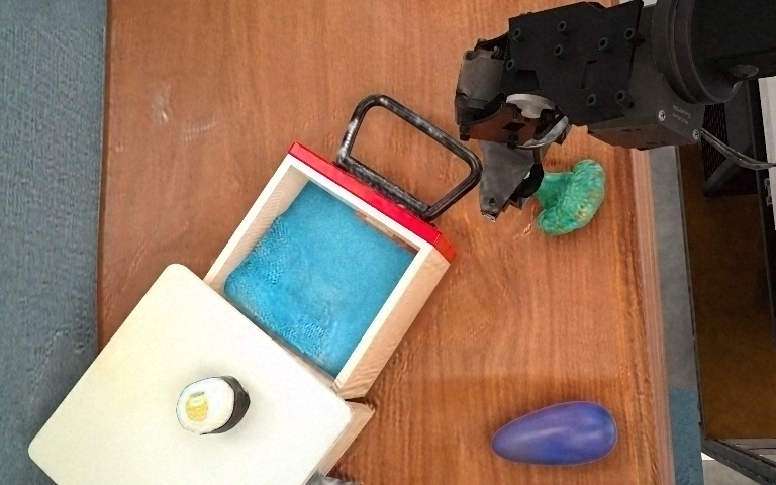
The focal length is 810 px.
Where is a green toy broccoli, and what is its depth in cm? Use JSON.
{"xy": [560, 215], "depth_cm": 53.4}
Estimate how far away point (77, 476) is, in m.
0.486
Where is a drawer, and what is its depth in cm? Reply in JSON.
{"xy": [402, 209], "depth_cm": 49.1}
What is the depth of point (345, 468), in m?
0.558
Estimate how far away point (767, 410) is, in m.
0.970
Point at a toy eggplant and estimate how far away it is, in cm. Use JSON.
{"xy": [563, 432], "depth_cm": 49.8}
